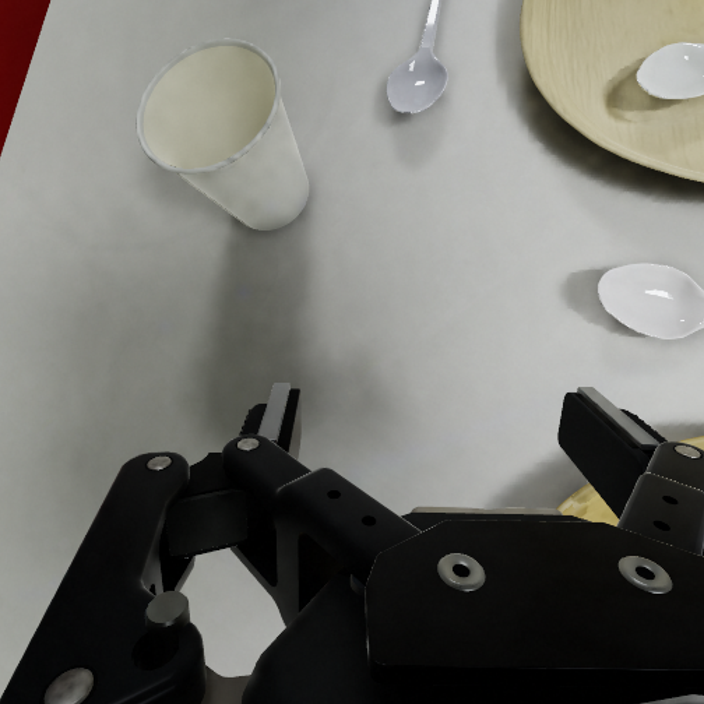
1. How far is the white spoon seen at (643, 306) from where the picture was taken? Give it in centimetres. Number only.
24.5
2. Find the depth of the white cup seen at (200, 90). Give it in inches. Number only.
10.0
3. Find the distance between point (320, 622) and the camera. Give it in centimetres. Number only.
7.2
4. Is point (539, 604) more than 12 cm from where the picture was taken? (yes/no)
no
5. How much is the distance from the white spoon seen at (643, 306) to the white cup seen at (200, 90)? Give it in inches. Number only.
10.4
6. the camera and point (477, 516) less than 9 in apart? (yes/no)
yes
